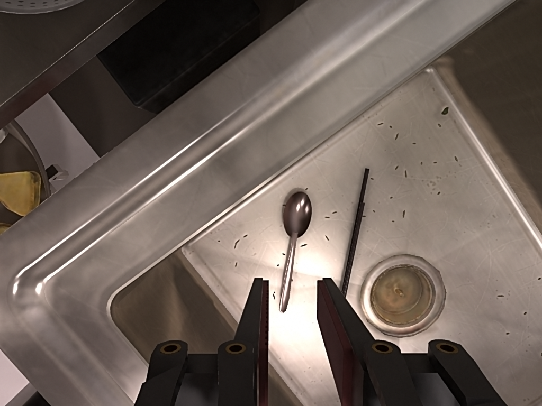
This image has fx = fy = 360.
### Estimate depth: the surface at (142, 235). Use metres. Reply in plain English.
The depth of the surface at (142, 235) is 0.257 meters.

### What's the camera's distance to the sink drain strainer at (391, 297) (metres)? Reply in plain English.
From where the picture was taken, the sink drain strainer at (391, 297) is about 0.501 meters away.

### I need to know: is the dark chopstick at (360, 209) over 0.2 meters from the camera?
yes

### Farther one, the surface at (291, 279) or the surface at (451, 345)? Reply in plain English.
From the camera's viewpoint, the farther of the surface at (291, 279) and the surface at (451, 345) is the surface at (291, 279).

### The steel spoon at (298, 215) — depth (metres)? Reply in plain English.
The photo places the steel spoon at (298, 215) at a depth of 0.454 meters.

